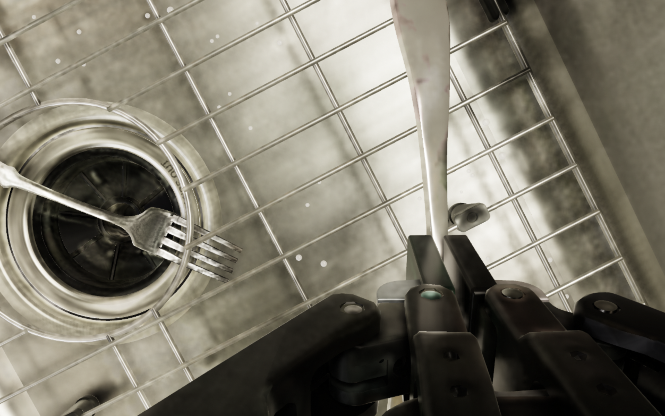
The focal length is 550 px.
Input: the depth at the fork near (154, 227)? Round it. Spell it out.
Output: thirty-one centimetres
Input: Estimate the distance between the camera and the wire grid near (81, 413). Round it. Spell it out.
Output: twenty-nine centimetres
Input: Say whether the spot at pixel (451, 370) is located less than 4 centimetres from the camera that shot this. (yes/no)
Output: no
Input: Which has the larger depth value, the spot at pixel (382, 74) or the spot at pixel (523, 372)?
Output: the spot at pixel (382, 74)
Input: At what distance from the camera does the spot at pixel (243, 296) appear? Round it. Spell it out.
Output: thirty-two centimetres
